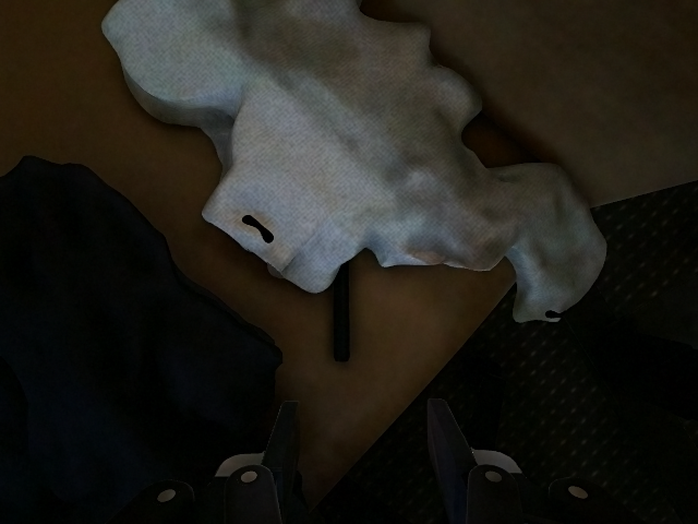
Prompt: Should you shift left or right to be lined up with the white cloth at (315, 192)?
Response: Left.

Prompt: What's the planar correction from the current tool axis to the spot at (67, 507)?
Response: Left: 15.1 centimetres; down: 7.1 centimetres.

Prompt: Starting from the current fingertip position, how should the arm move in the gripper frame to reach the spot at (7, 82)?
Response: Left: 25.2 centimetres; up: 17.2 centimetres; forward: 14.8 centimetres.

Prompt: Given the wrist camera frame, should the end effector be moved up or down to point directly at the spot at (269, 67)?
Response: Up.

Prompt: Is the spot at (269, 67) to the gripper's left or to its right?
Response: Left.

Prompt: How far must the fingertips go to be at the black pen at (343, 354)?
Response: 9.6 centimetres.

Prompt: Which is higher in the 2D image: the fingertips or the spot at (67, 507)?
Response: The fingertips.

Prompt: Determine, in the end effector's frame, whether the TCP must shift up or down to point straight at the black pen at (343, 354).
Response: Down.

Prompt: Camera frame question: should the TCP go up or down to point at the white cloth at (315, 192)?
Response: Up.

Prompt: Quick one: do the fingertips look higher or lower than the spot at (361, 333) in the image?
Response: Lower.

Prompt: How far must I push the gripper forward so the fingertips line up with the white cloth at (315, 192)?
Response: 8.8 centimetres.

